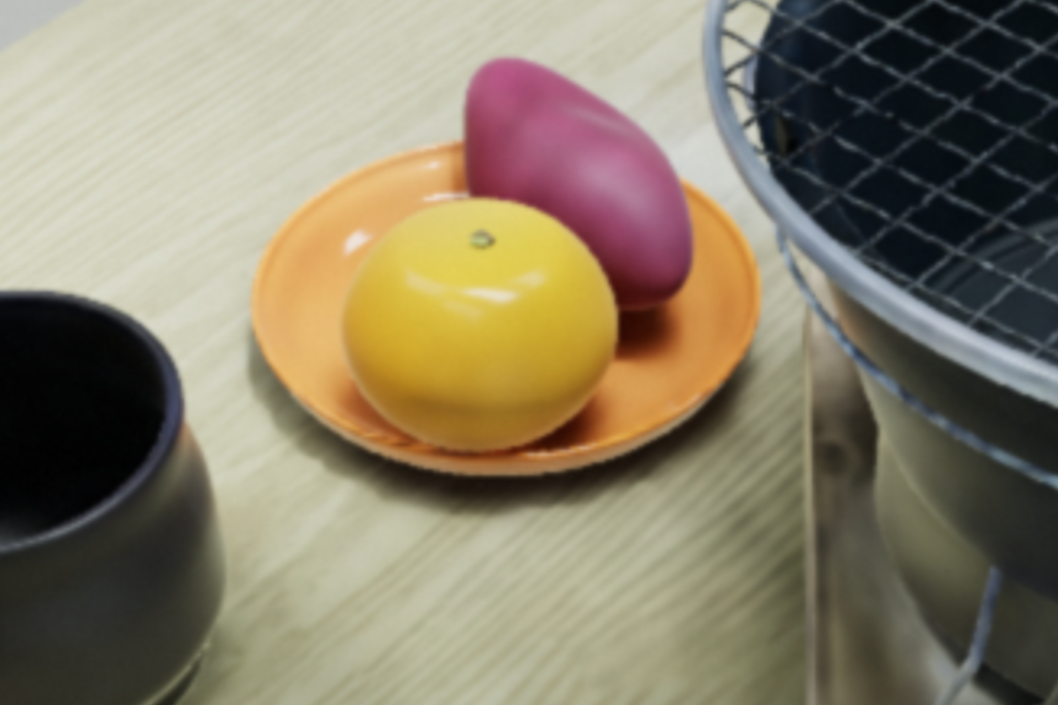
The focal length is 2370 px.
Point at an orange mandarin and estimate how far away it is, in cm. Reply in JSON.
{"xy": [512, 334], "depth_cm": 63.6}
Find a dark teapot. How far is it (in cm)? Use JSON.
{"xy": [76, 586], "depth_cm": 56.5}
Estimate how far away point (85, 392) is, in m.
0.641
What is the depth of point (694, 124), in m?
0.790
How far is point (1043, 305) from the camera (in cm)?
60.2
